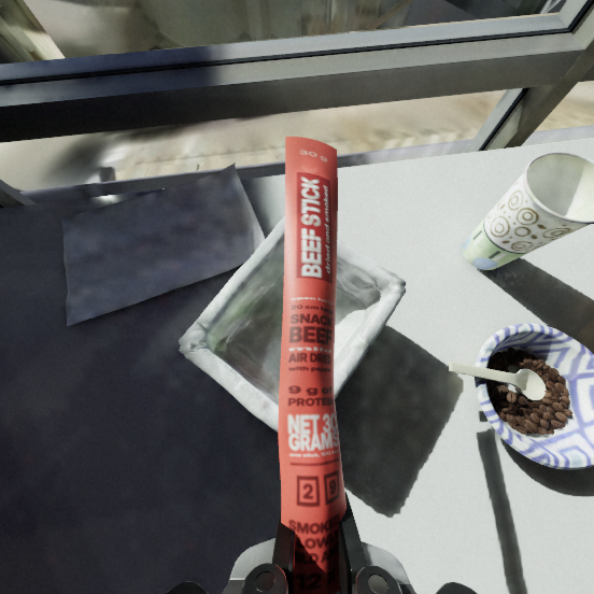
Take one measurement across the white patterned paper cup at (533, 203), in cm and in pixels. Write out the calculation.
Real size ≈ 7.8 cm
Opposite edges: (521, 175), (551, 242)
Size in pixels = √((551 − 521)² + (242 − 175)²) = 73 px
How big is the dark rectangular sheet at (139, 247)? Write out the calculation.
Real size ≈ 27.9 cm
Opposite edges: (65, 272), (253, 211)
Size in pixels = √((253 − 65)² + (272 − 211)²) = 198 px
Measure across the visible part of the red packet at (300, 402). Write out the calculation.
Real size ≈ 2.4 cm
Opposite edges: (278, 403), (334, 401)
Size in pixels = √((334 − 278)² + (403 − 401)²) = 56 px
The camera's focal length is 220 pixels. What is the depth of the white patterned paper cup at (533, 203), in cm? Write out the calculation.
Distance from the camera = focal length × real size ÷ size in pixels = 220 × 7.8 ÷ 73 = 23.5 cm
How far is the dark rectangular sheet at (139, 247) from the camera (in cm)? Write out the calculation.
Distance from the camera = focal length × real size ÷ size in pixels = 220 × 27.9 ÷ 198 = 31.0 cm
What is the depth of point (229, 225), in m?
0.333
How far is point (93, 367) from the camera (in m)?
0.283
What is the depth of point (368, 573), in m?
0.063
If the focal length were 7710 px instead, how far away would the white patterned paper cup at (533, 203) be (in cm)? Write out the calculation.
Distance from the camera = focal length × real size ÷ size in pixels = 7710 × 7.8 ÷ 73 = 823.8 cm
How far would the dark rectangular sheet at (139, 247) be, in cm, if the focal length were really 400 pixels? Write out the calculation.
Distance from the camera = focal length × real size ÷ size in pixels = 400 × 27.9 ÷ 198 = 56.4 cm
